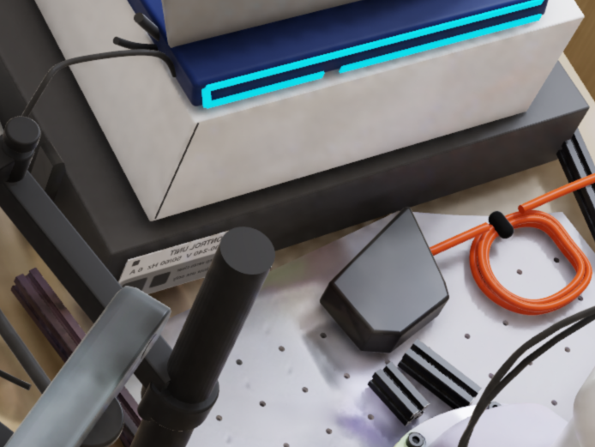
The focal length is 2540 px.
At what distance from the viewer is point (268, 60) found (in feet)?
6.205

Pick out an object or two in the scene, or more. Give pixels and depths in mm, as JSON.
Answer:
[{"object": "white box", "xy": [417, 105], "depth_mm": 2050}, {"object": "power adapter brick", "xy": [406, 297], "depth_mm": 2071}]

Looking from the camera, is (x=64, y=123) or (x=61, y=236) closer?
(x=61, y=236)

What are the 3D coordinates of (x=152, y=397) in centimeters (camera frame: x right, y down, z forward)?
(-9.5, 11.4, 166.7)

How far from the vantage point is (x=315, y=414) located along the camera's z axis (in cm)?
202.0

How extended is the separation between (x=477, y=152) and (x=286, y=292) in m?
0.213

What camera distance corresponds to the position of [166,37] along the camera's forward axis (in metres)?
1.875

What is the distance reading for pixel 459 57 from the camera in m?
2.016

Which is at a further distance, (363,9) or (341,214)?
(341,214)

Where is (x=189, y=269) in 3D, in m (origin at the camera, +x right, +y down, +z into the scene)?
(-0.087, 0.037, 2.047)

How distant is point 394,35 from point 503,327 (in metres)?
0.305

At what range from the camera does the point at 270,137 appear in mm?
1961

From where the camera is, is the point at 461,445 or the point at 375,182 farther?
the point at 375,182

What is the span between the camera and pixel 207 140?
1910mm

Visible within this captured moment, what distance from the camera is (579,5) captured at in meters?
3.027

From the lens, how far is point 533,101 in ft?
7.162

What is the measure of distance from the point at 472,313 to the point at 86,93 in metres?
0.374

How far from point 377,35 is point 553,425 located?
1.066 feet
